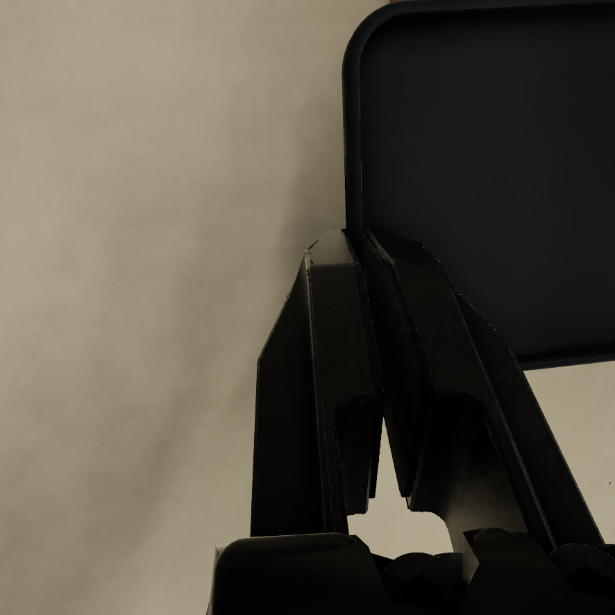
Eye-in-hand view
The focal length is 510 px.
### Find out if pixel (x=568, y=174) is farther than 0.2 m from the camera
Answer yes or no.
No

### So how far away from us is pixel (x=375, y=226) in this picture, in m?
0.108 m

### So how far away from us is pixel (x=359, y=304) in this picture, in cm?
7.0 cm

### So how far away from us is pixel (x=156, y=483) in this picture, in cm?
20.1 cm

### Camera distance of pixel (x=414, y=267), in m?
0.076 m

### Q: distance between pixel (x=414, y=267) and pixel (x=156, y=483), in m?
0.165 m

